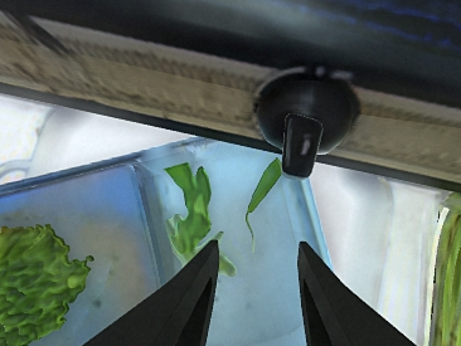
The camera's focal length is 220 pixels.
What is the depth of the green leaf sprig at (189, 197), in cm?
17.8
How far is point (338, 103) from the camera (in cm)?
10.5
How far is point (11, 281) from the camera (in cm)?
14.5
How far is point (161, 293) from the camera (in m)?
0.06
